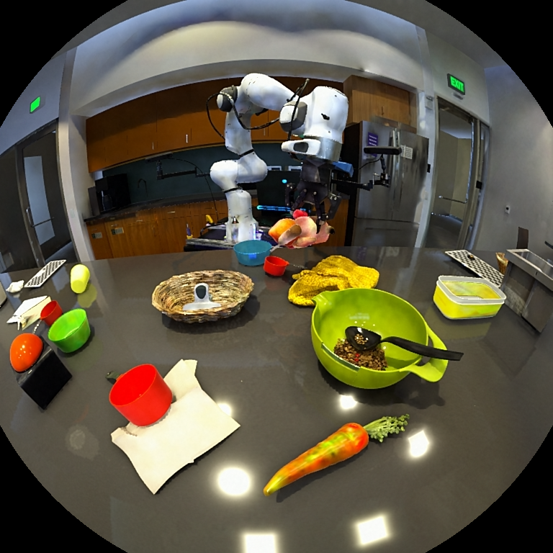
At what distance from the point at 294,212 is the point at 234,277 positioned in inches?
8.37

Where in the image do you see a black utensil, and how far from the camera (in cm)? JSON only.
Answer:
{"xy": [356, 333], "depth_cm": 37.6}

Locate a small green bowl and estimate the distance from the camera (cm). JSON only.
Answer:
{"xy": [65, 334], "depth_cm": 33.9}

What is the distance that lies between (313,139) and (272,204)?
3.811ft

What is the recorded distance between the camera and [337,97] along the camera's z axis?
0.328 m

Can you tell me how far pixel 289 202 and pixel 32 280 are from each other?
1.193 m

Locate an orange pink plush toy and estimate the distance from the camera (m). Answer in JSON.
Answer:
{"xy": [286, 227], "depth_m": 0.465}

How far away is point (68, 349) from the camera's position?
294 millimetres

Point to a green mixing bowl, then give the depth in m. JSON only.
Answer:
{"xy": [363, 312], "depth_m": 0.389}

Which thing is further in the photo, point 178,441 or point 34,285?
point 34,285

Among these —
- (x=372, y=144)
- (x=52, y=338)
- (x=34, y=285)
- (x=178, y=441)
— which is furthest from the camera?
(x=372, y=144)

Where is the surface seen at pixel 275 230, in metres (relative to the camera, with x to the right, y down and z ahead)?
(-0.002, -0.102, 0.477)

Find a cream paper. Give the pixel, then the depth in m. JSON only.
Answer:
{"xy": [190, 412], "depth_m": 0.240}

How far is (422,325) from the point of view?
286 millimetres

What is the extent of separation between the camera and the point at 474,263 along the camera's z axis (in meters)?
0.642

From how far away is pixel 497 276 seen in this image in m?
0.547

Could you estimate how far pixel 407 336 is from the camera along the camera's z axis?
12.57 inches

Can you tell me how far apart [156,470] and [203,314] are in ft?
0.931

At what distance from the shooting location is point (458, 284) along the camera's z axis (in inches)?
17.96

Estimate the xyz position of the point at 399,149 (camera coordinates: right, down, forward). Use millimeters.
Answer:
(501, -519, 677)

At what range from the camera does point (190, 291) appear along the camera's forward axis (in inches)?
19.54

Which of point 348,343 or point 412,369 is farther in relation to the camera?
point 348,343
